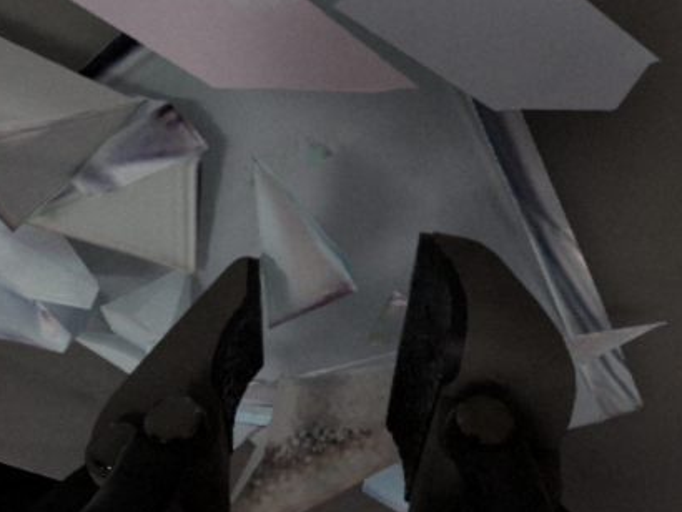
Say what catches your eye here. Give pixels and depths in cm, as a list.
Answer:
- folded paper [286,250]: 11.8 cm

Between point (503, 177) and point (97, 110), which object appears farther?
point (503, 177)

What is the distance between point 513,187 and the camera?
163 mm

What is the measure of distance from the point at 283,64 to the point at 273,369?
14.0cm

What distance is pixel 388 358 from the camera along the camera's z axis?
0.172m

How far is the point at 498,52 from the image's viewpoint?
106mm

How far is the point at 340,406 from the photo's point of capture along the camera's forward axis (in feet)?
0.468

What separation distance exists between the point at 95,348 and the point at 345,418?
0.377ft

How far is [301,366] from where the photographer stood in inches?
8.68

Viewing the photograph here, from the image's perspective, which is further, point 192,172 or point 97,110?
point 192,172

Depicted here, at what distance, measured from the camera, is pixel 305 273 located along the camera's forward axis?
11.7 centimetres

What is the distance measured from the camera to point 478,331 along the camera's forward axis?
8.5 centimetres

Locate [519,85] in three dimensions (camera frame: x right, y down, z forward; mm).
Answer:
(34, -32, 111)

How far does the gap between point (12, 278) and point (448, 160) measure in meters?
0.128

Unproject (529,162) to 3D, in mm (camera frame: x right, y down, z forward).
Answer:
(51, -25, 157)

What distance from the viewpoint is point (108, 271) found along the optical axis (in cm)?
18.9

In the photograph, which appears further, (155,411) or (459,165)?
(459,165)
